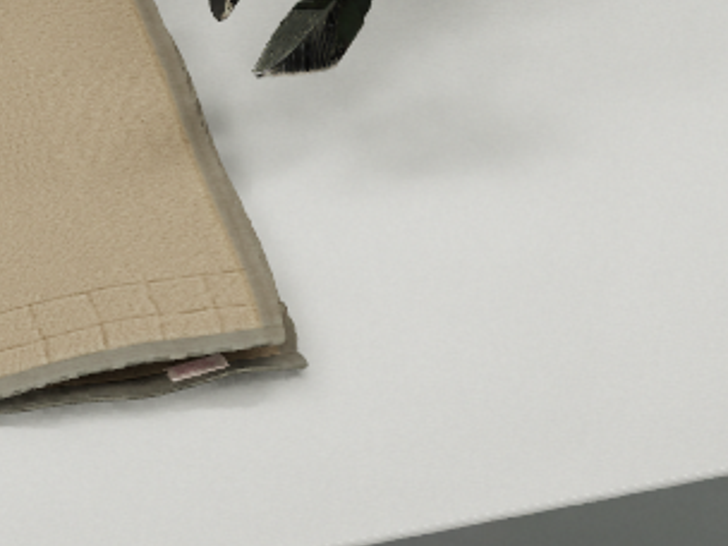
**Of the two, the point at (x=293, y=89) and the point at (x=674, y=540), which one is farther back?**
point at (x=674, y=540)

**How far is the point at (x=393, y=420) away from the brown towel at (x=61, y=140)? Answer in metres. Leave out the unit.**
0.30

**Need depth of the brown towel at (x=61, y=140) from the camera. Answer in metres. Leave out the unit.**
3.60

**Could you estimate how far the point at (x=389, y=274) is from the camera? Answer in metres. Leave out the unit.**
3.53

